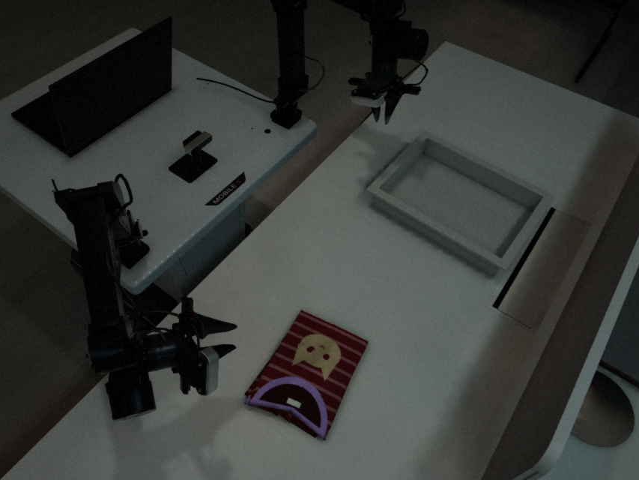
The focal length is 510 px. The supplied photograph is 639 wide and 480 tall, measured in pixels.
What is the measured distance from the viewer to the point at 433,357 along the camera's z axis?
3.529 ft

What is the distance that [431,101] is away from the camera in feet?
5.19

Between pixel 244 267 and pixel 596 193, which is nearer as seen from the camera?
pixel 244 267

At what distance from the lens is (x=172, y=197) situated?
50.79 inches

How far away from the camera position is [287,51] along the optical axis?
127.6 centimetres

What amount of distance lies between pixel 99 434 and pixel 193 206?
0.57 meters

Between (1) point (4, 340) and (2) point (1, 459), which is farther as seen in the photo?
(1) point (4, 340)

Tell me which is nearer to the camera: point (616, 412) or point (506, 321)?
point (616, 412)

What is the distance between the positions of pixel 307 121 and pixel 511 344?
82.2 cm

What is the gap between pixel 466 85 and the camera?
163.7cm

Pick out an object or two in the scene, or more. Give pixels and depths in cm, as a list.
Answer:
- hatch cover (532, 301): 117.1 cm
- tub (441, 211): 131.2 cm
- laptop (111, 94): 131.6 cm

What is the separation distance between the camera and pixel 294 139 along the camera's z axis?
4.740 feet

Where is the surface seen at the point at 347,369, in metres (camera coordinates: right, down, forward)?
(0.055, 0.260, 1.027)

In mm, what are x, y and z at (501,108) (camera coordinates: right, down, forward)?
(555, -401, 1579)

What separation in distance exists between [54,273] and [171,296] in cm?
56.1

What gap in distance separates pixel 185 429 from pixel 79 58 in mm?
1269

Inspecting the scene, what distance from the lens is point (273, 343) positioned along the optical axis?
1070 millimetres

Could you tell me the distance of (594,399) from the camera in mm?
1033
